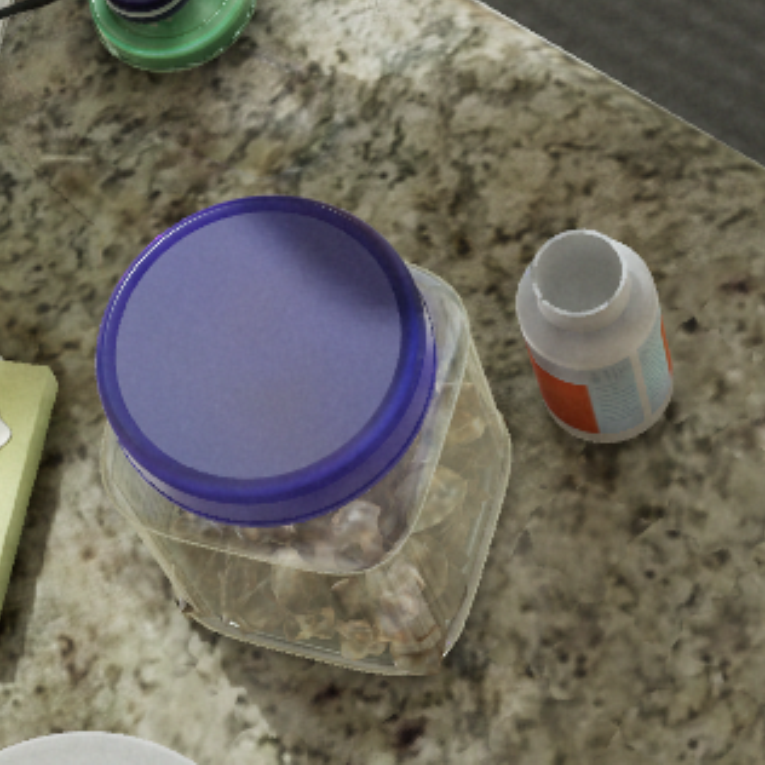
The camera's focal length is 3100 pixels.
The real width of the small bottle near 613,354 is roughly 5.0 centimeters.
